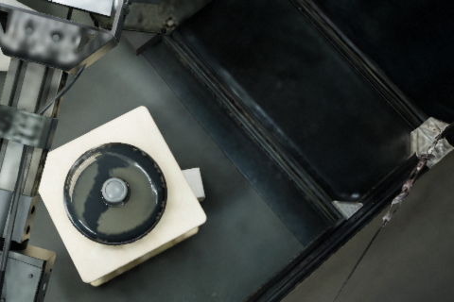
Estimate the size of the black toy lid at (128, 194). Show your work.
Physical size ≈ 11.4 cm
Edges: (62, 194), (167, 194)
Apparent size = 167 − 62 = 105 px
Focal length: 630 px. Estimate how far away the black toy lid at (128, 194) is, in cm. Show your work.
Distance = focal length × physical size ÷ apparent size = 630 × 11.4 ÷ 105 = 68.4 cm
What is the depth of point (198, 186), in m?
0.771
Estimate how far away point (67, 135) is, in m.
0.823
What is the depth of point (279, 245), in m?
0.792
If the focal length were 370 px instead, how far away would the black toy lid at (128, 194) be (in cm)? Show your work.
Distance = focal length × physical size ÷ apparent size = 370 × 11.4 ÷ 105 = 40.2 cm
